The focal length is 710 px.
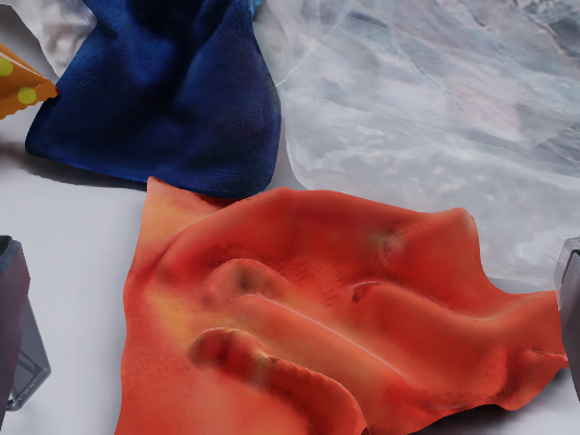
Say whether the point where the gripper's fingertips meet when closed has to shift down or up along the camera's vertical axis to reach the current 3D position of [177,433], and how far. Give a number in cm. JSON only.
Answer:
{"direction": "down", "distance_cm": 7.0}

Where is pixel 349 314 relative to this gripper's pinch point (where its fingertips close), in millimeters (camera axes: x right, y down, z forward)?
(24, 32, 179)

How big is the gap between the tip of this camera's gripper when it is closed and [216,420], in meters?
0.161

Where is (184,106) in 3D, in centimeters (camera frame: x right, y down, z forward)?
(-5.6, -6.0, 38.0)

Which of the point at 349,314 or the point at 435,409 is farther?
the point at 349,314

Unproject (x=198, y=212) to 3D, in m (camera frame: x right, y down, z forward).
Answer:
(-0.044, -0.002, 0.342)

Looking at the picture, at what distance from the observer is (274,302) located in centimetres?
29.2

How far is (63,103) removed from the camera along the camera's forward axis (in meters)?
0.369

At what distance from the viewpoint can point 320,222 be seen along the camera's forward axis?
1.051 feet

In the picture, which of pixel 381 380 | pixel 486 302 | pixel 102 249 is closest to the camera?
pixel 381 380

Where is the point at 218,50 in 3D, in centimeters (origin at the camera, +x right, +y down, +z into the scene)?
(-3.5, -8.2, 35.1)

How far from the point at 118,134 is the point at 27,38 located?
0.141 m

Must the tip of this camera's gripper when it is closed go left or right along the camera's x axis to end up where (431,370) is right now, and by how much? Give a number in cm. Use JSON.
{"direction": "right", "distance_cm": 5.7}

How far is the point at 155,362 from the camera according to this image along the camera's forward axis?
272 mm

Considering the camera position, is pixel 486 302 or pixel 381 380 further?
pixel 486 302

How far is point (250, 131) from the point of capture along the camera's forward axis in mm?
363

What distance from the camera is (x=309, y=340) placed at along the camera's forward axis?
10.89 inches

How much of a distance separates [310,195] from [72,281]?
0.116m

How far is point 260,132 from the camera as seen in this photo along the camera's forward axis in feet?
1.185

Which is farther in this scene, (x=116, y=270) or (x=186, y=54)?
(x=186, y=54)

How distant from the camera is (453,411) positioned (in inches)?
10.68

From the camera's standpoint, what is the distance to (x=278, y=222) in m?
0.321

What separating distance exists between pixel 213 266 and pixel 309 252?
1.75 inches

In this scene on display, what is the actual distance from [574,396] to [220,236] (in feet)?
0.531

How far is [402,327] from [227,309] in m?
0.072

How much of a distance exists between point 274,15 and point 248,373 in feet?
0.623

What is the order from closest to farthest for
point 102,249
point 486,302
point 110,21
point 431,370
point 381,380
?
1. point 381,380
2. point 431,370
3. point 486,302
4. point 102,249
5. point 110,21
